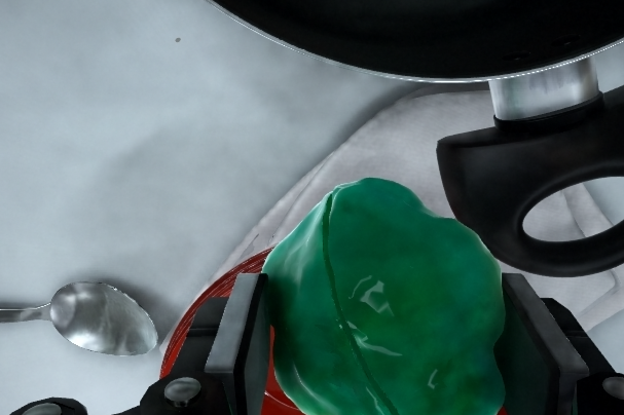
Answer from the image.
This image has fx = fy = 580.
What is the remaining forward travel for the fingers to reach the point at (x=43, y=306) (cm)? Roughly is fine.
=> 15 cm.
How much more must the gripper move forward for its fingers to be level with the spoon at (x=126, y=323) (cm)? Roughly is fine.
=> 14 cm.
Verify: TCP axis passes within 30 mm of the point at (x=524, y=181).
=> No.
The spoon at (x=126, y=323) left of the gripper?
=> Yes.
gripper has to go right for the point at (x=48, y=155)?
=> No.
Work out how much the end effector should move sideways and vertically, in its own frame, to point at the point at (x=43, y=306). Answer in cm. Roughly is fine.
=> 16 cm left / 9 cm down.
